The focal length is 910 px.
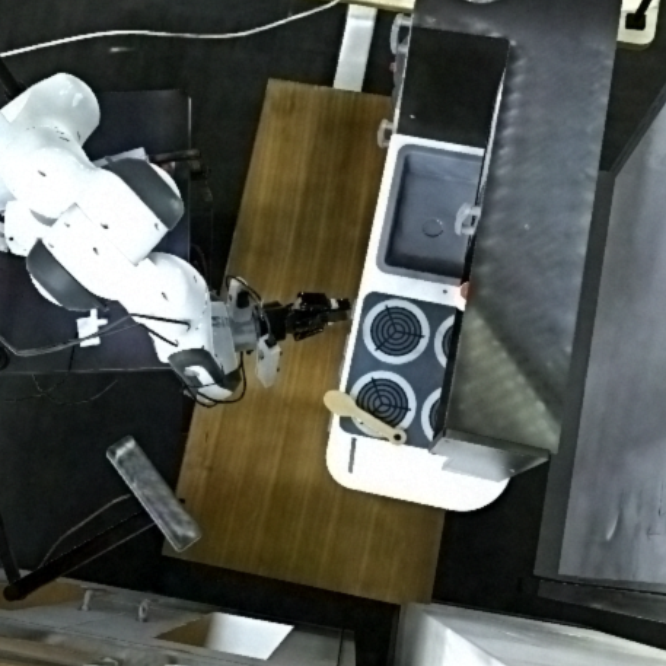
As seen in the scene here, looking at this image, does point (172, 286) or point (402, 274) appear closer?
point (172, 286)

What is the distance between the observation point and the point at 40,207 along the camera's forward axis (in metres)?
1.131

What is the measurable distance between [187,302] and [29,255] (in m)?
0.206

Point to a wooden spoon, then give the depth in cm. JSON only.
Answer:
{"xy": [343, 401], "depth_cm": 157.3}

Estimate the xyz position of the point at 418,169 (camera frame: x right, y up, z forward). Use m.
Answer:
(0.163, 0.311, 1.748)

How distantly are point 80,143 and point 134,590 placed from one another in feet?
4.506

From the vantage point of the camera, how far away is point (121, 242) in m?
1.111

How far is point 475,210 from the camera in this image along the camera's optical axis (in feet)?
4.317

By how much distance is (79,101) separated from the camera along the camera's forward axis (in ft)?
4.385

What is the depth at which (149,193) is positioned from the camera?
43.75 inches

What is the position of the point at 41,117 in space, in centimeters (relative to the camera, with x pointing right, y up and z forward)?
(-40.5, 30.0, 124.8)

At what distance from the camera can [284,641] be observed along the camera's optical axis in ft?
5.748

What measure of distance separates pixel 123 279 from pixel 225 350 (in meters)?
0.364

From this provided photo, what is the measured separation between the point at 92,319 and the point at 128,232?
0.634 metres

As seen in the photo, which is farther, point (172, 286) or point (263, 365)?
point (263, 365)

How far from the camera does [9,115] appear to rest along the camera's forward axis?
1320mm

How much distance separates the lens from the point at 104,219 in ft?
3.613
